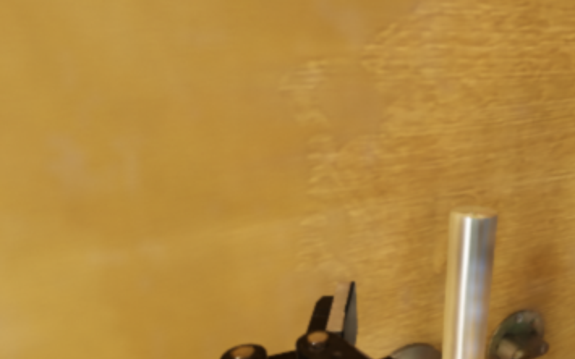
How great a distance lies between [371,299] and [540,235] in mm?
115

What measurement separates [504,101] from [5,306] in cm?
22.9

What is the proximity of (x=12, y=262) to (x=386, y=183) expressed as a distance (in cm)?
14.6

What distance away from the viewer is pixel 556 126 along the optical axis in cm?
20.7

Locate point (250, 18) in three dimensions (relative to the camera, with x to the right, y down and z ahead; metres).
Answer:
(-0.008, -0.057, 0.170)

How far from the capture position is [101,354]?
18.0 centimetres

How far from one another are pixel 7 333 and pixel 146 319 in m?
0.044

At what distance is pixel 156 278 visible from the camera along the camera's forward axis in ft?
0.587

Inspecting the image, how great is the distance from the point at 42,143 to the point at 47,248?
3.7 centimetres

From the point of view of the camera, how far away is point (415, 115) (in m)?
0.189

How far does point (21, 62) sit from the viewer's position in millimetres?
161

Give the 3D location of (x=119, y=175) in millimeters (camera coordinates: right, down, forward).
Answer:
(-56, 1, 171)

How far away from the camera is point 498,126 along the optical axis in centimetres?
19.9

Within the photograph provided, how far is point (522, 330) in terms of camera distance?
0.227 m

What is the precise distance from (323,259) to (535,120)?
0.137 meters

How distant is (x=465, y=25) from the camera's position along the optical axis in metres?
0.187

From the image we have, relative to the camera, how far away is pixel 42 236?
169 mm

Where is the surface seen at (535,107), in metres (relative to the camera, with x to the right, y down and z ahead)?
(0.135, -0.039, 0.202)
